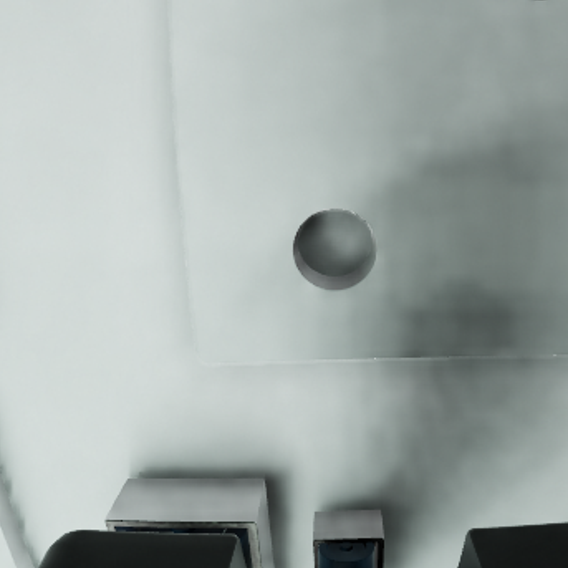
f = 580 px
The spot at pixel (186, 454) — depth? 6 in
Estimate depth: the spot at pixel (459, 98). 4 in
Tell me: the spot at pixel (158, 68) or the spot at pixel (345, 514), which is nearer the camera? the spot at pixel (158, 68)
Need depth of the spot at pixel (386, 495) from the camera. 6 in
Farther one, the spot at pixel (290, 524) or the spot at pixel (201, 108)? the spot at pixel (290, 524)
